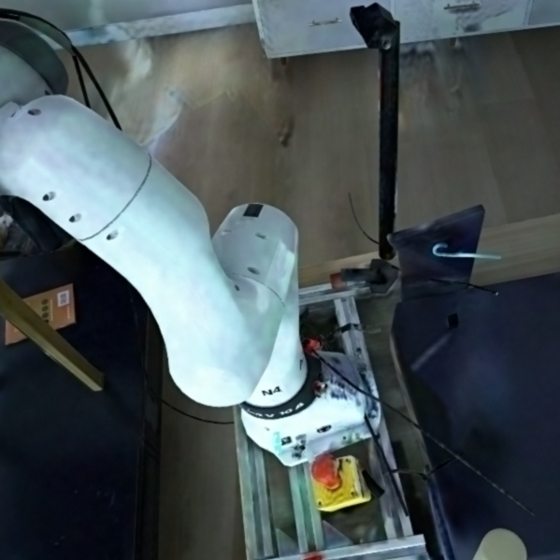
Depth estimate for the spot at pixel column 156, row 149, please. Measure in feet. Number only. 8.2
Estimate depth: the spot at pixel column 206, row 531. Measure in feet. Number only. 5.2
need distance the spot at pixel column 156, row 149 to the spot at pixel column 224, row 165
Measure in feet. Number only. 1.1
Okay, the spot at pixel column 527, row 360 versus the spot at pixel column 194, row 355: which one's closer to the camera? spot at pixel column 194, row 355
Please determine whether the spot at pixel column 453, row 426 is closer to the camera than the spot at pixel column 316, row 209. yes
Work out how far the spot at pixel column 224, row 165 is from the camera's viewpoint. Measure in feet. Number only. 7.8
